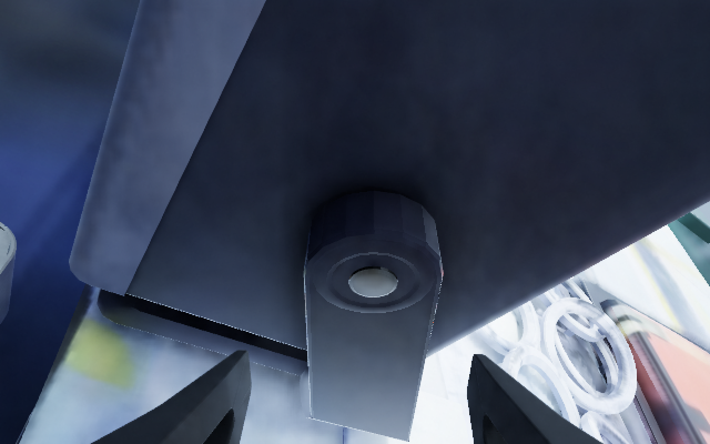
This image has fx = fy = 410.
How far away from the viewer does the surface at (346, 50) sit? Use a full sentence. The distance between the camera and the surface at (346, 50) comes out to 69mm.
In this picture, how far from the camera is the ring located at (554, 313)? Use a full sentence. In this image, the depth of the ring located at (554, 313) is roughly 315mm.
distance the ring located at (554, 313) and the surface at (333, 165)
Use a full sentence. The distance from the ring located at (554, 313) to the surface at (333, 165) is 289mm.
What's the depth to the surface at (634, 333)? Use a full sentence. The image puts the surface at (634, 333) at a depth of 365mm.
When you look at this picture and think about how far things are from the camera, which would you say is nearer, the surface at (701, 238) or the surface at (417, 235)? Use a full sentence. From the camera's viewpoint, the closer of the surface at (701, 238) and the surface at (417, 235) is the surface at (417, 235).
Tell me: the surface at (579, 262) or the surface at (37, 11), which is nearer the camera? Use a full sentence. Of the surface at (579, 262) and the surface at (37, 11), the one in front from the camera's view is the surface at (579, 262).
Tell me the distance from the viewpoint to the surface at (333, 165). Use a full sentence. The distance between the lens and the surface at (333, 165) is 87mm.
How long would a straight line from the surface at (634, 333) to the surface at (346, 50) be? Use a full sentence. Going straight from the surface at (634, 333) to the surface at (346, 50) covers 407mm.
